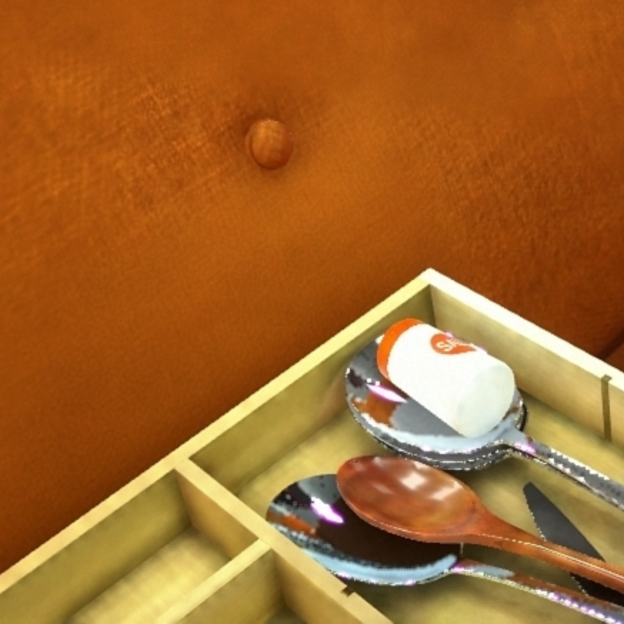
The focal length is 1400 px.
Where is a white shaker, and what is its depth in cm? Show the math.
Location: (436, 361)
Edges: (378, 346), (508, 411)
Span in the image = sqrt((508 - 378)^2 + (411 - 346)^2) = 145 px
True span ≈ 6.1 cm
Distance from the camera = focal length * true span / span in the image = 1400 * 6.1 / 145 = 58.9 cm
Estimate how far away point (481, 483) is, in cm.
58.1
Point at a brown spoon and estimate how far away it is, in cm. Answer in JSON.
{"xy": [410, 506], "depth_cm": 56.2}
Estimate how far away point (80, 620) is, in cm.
55.6
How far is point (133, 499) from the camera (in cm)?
55.8
